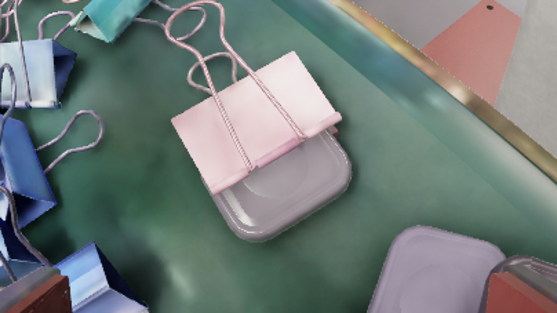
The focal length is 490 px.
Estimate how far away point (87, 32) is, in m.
0.242
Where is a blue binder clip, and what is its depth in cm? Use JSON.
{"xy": [88, 275], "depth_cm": 13.5}
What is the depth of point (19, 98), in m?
0.218
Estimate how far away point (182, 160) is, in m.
0.190
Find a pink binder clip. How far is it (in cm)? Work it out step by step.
Position in the image: (239, 123)
Endpoints: (172, 122), (294, 52)
Apparent size = √((294 - 172)² + (122 - 52)²) = 141 px
Actual size ≈ 5.1 cm
Distance = focal length × actual size / apparent size = 490 × 5.1 / 141 = 17.7 cm
